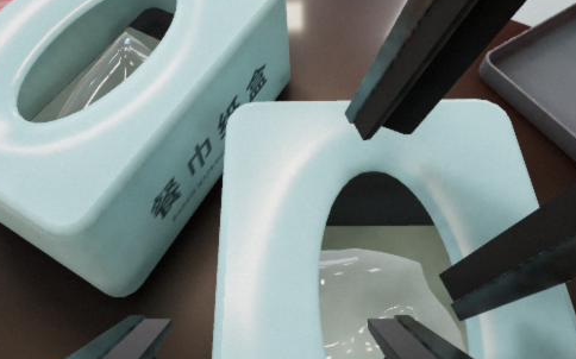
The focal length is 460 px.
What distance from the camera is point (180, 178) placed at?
200 millimetres

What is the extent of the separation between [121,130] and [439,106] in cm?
12.1

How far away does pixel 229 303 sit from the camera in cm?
14.2

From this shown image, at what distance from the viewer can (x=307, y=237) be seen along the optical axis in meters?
0.154

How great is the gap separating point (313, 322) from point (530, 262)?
2.60 inches

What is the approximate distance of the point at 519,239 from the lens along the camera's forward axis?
103 mm

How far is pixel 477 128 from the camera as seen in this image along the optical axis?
0.565 feet

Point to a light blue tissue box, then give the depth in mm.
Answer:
(111, 216), 164 mm

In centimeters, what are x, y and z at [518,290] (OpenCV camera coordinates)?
(5.0, 2.4, 10.4)

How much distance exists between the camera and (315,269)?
0.495 ft

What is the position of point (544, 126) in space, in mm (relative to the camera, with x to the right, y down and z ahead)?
(142, -30, 260)

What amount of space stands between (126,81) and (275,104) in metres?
0.063

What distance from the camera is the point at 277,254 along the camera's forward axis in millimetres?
150

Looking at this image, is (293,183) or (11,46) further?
(11,46)

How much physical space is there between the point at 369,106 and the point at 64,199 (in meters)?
0.107

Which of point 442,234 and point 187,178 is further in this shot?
point 187,178

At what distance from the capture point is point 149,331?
0.389ft

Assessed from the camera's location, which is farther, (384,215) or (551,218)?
(384,215)
